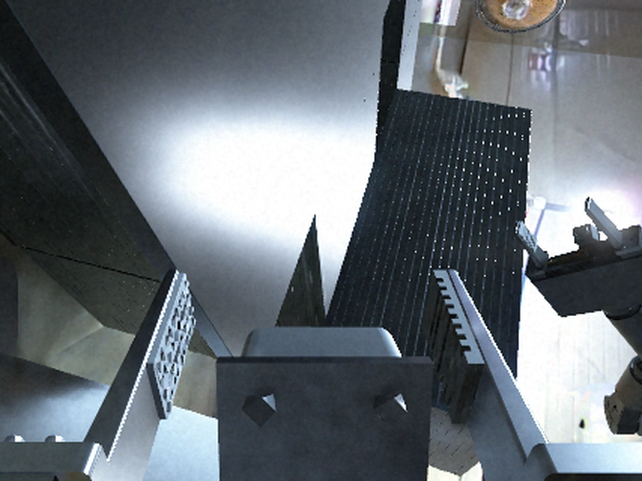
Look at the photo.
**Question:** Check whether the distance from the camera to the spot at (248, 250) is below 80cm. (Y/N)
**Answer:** Y.

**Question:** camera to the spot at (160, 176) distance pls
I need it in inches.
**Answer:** 8in.

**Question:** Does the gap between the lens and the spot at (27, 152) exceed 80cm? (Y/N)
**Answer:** N.

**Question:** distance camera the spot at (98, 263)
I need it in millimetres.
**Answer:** 846mm.

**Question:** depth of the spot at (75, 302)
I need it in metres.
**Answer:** 1.08m.

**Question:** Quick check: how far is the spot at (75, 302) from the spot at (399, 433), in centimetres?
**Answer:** 118cm.

